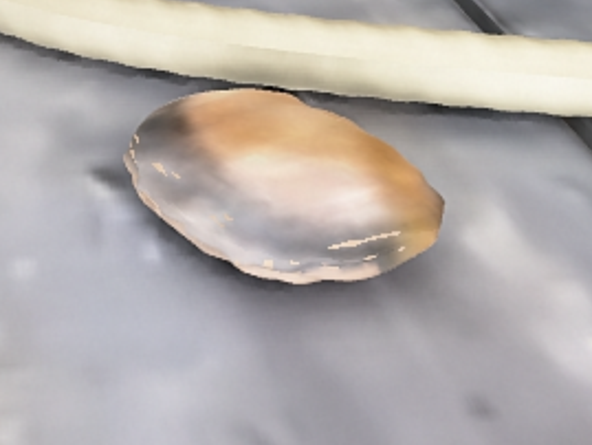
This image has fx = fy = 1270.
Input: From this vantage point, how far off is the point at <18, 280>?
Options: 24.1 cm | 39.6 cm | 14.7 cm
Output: 14.7 cm
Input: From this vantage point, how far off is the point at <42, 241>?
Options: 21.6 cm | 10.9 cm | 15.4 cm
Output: 15.4 cm
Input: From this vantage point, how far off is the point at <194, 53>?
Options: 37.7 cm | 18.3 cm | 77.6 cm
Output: 18.3 cm
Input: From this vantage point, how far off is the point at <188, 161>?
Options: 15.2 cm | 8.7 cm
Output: 15.2 cm
